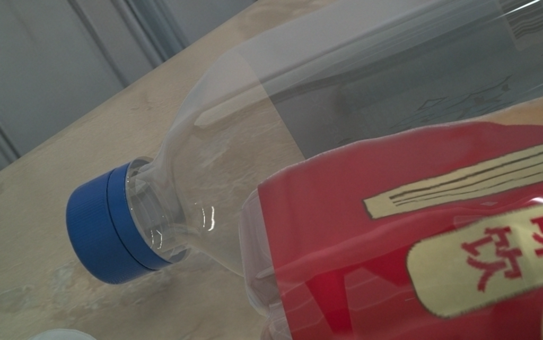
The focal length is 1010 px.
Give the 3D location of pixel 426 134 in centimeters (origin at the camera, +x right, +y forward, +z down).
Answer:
(2.3, 14.7, -0.5)

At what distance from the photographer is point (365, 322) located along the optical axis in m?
0.120

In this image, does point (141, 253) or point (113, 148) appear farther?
point (113, 148)

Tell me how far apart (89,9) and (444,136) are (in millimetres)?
457

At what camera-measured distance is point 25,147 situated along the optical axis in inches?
22.73

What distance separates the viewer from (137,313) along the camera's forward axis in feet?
0.971

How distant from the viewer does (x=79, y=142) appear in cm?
47.5

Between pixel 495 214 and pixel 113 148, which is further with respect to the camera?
pixel 113 148

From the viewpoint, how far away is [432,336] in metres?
0.119

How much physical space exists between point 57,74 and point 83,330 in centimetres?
29.7

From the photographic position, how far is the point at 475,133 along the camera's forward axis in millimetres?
143

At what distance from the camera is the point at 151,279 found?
311 mm

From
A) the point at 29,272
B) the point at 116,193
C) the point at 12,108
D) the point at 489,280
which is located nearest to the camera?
the point at 489,280

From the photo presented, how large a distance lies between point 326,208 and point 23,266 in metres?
0.260

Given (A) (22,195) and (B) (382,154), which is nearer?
(B) (382,154)

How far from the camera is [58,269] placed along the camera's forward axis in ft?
1.165

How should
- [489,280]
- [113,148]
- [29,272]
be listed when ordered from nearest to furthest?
1. [489,280]
2. [29,272]
3. [113,148]

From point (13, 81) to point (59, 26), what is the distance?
0.040m

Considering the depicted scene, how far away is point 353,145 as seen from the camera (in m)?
0.150

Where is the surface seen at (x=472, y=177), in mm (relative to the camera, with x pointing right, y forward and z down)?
(26, 133, 1)

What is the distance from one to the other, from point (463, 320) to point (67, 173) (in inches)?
13.55

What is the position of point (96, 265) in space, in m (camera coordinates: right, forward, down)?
(-0.047, 0.274, 0.026)

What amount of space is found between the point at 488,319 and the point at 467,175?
2.3 centimetres
